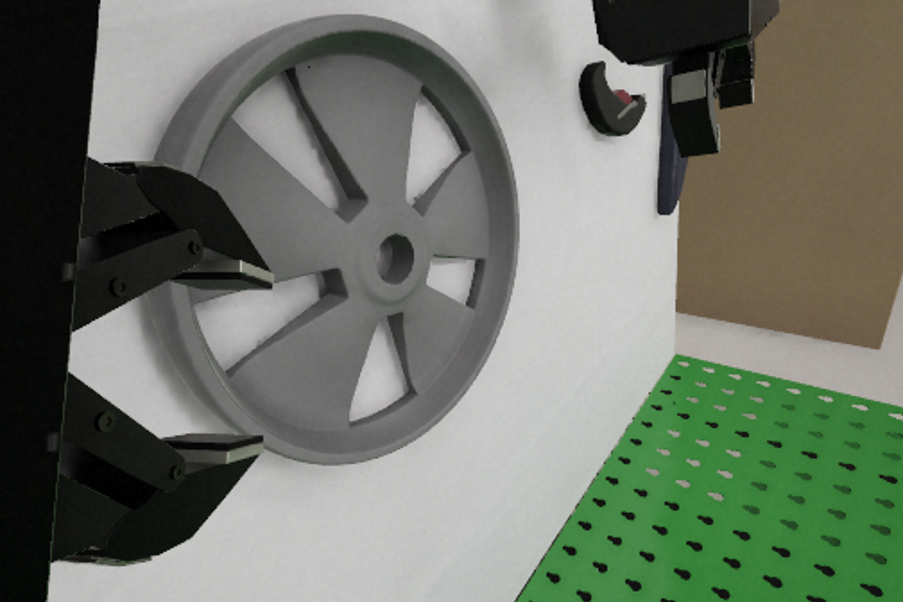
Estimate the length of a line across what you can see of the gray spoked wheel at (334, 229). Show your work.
Actual size ≈ 26.6 cm
Edge pixels: (321, 465), (346, 14)
Size in pixels = sqrt((346 - 321)^2 + (465 - 14)^2) = 452 px
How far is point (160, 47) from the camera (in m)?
0.24
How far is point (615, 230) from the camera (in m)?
0.69
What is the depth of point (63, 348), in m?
0.07
